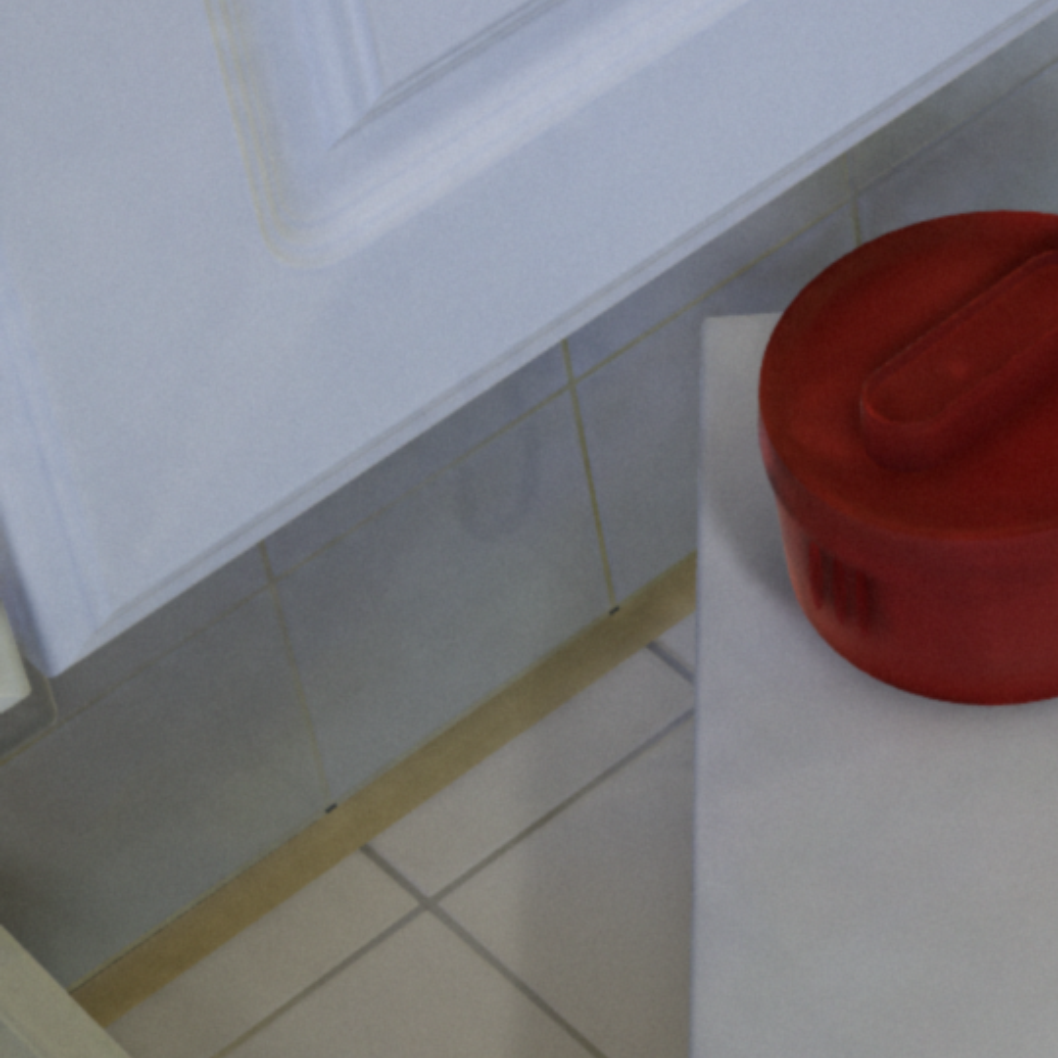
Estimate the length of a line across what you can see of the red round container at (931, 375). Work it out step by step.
Actual span ≈ 13.3 cm
Edge pixels: (993, 211), (993, 704)
Span in pixels = 704 - 211 = 493 px
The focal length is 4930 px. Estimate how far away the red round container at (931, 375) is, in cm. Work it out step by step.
Distance = focal length * actual span / span in pixels = 4930 * 13.3 / 493 = 133.0 cm
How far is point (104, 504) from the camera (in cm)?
87.9
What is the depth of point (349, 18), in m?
0.86
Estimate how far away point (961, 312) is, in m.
1.24
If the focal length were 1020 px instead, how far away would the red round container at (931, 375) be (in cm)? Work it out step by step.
Distance = focal length * actual span / span in pixels = 1020 * 13.3 / 493 = 27.5 cm
